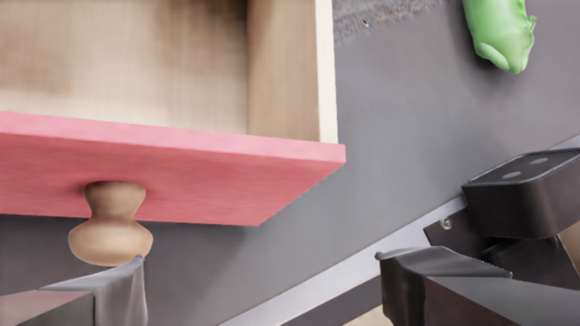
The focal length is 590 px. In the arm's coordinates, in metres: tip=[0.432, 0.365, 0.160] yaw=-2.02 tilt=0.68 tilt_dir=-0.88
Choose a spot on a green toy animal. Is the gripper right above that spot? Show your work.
Green toy animal: at (498, 28)
Where the gripper would land: (183, 311)
Error right in the picture ≈ 0.146 m
Error up in the picture ≈ 0.139 m
Picture right, in the arm's axes = (cos(yaw), sin(yaw)) = (cos(-2.02), sin(-2.02)) = (-0.434, -0.901)
Picture up, in the arm's axes = (-sin(yaw), cos(yaw)) = (0.901, -0.434)
Move = error right × picture right + error up × picture up = 0.146 × (-0.434, -0.901) + 0.139 × (0.901, -0.434) = (0.062, -0.192) m
Goal = tip + move = (0.432, 0.365) + (0.062, -0.192) = (0.494, 0.173) m
Distance to move = √(0.062² + (-0.192)²) = 0.202 m
Lined up (within 0.02 m)? 0.202 ≥ 0.02, so no
